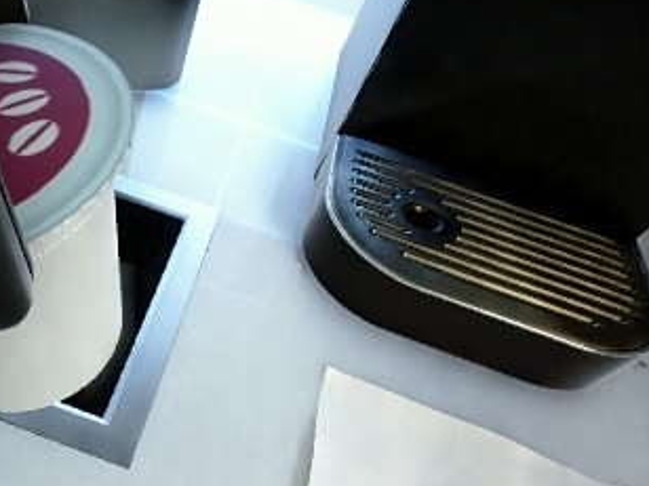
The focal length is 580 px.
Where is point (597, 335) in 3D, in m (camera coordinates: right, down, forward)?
(0.130, 0.052, 0.351)

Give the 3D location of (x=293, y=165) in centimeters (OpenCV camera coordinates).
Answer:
(-2.9, -5.4, 44.1)

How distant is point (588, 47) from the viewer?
1.237 feet

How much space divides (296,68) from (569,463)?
378 millimetres

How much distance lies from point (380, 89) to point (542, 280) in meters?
0.14

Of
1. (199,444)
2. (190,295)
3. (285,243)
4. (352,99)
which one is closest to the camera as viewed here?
(199,444)

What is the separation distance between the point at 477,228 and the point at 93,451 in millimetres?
259

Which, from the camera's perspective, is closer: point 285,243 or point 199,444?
point 199,444

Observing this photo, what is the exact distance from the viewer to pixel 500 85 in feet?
1.28

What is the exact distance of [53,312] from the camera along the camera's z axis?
0.233 feet

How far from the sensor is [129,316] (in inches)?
24.74

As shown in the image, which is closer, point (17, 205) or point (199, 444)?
point (17, 205)

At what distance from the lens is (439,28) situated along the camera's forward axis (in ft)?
1.22

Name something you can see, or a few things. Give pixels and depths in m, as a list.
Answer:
- coffee maker drip tray (464, 339): 0.349 m

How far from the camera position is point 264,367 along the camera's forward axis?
29.5cm

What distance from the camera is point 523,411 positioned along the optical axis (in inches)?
13.83

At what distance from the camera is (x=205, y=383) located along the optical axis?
27.2 cm

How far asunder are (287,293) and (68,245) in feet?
0.91
